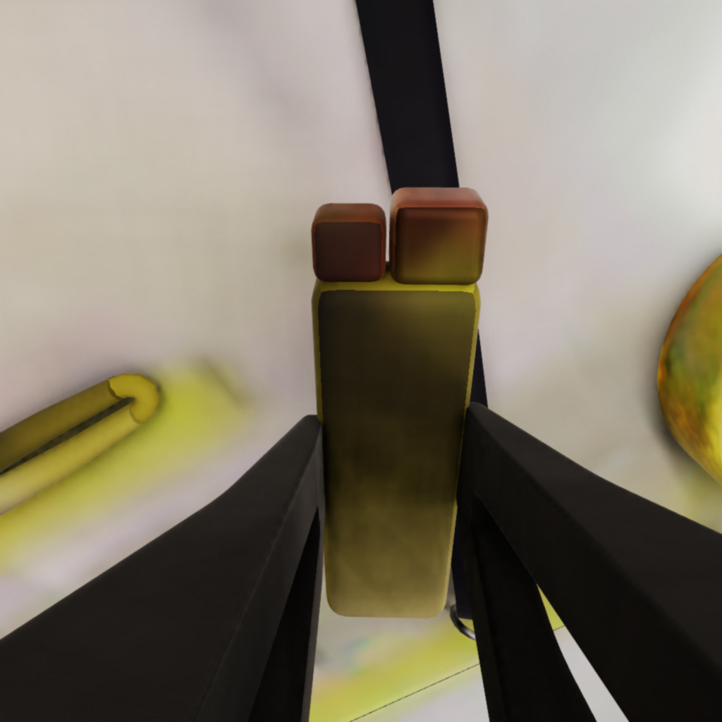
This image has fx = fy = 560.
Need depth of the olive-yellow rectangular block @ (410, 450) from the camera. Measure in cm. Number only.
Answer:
8.4
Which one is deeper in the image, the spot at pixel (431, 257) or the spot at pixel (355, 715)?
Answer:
spot at pixel (355, 715)
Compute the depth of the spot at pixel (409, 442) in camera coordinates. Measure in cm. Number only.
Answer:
8.3
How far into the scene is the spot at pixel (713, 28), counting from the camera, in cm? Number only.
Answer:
13.4
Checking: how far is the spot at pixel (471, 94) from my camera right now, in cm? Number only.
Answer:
13.8
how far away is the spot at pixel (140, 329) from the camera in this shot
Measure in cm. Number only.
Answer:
15.9
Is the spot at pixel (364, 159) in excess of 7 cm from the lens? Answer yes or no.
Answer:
yes
